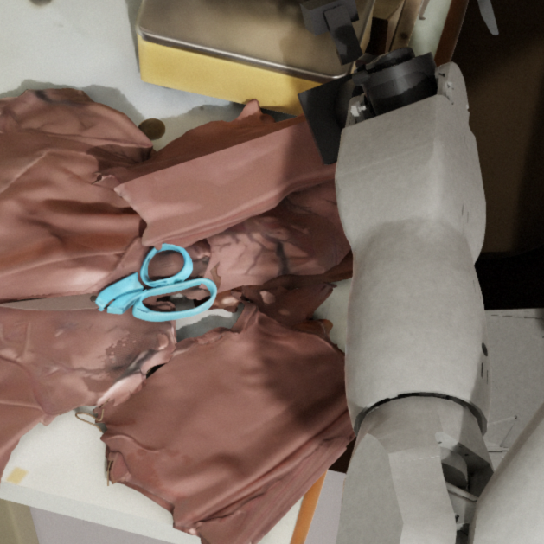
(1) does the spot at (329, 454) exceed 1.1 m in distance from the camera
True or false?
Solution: True
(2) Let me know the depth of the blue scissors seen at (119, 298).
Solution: ~1.77 m
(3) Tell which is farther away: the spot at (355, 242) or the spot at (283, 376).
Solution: The spot at (283, 376)
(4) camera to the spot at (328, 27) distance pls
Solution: ~1.69 m
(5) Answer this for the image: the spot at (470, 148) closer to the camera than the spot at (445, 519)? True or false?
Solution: False
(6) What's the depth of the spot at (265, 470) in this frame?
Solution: ~1.70 m
